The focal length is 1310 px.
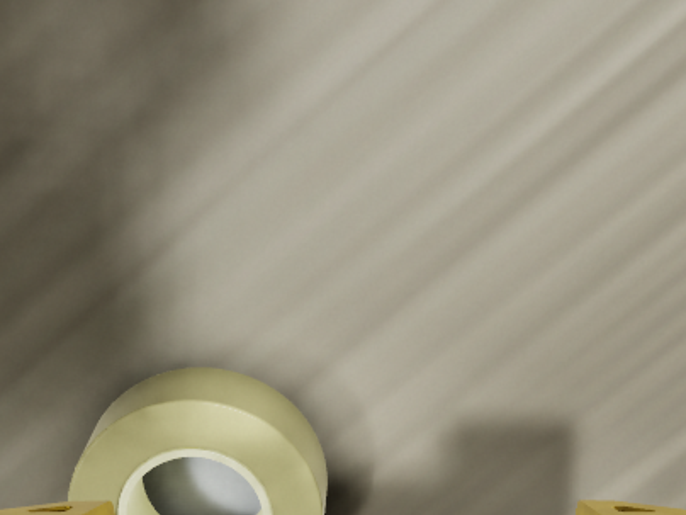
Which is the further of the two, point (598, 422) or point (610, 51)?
point (598, 422)

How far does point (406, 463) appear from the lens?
296mm

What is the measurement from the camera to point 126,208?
279 mm

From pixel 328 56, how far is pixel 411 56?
0.056 ft

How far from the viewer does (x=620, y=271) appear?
28.0 centimetres

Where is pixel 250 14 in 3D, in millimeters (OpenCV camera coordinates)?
(-19, -49, 265)

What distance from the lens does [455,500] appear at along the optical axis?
29.9cm

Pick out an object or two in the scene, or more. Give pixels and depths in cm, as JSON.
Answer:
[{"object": "pale yellow tape roll", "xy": [185, 510], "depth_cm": 30.2}]

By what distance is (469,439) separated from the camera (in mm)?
294

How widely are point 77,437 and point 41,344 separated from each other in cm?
2.3

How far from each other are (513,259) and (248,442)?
2.68 inches

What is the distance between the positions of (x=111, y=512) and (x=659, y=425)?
0.14 metres

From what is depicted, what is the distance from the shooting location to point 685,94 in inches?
10.51

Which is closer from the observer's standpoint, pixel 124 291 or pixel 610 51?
pixel 610 51

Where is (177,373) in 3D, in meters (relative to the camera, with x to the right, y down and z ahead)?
(-0.036, 0.025, 0.288)

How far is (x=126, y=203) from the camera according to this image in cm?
27.9

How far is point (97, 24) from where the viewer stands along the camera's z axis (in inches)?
10.51
